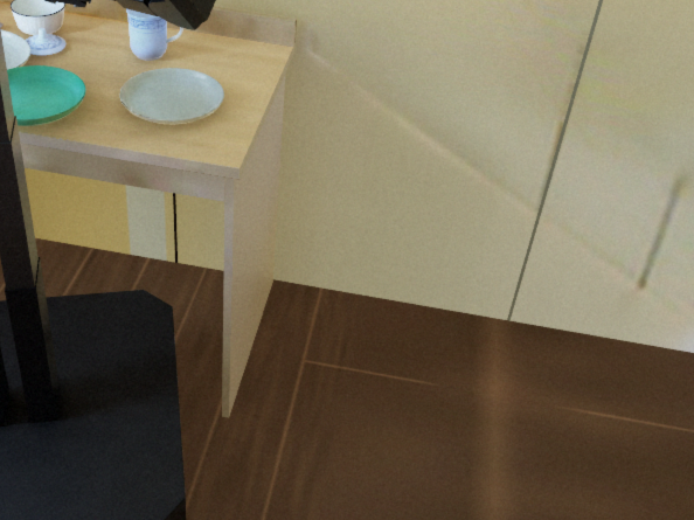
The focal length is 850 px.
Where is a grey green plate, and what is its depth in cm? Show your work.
Pixel: (161, 98)
Opposite edges: (119, 95), (224, 95)
Apparent size = 224 − 119 = 105 px
True size ≈ 20.0 cm
Distance from the camera = focal length × true size ÷ apparent size = 850 × 20.0 ÷ 105 = 161.9 cm
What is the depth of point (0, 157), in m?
1.27
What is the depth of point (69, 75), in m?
1.66
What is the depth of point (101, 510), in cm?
149.0
